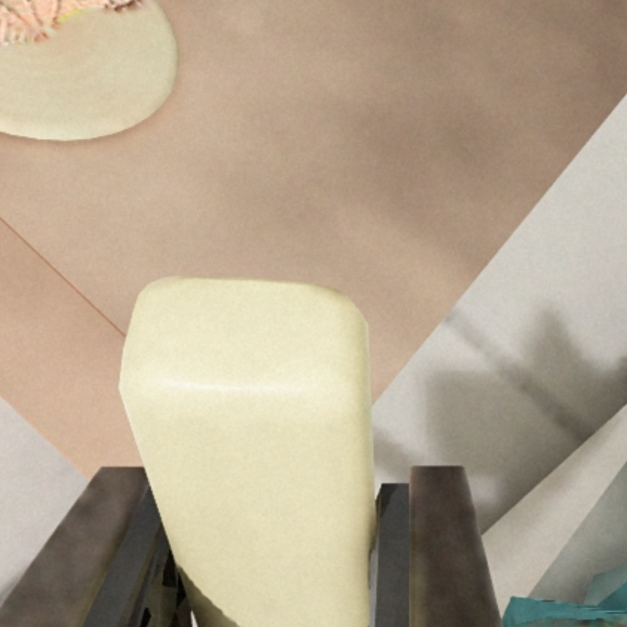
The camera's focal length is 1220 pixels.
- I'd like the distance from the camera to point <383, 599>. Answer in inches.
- 2.8 in
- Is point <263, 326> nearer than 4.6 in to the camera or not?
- Yes
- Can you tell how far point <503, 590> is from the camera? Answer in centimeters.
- 33.3 cm
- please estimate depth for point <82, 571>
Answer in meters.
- 0.074 m
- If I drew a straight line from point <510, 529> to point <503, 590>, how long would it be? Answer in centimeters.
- 48.6 cm
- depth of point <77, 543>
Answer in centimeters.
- 7.7 cm
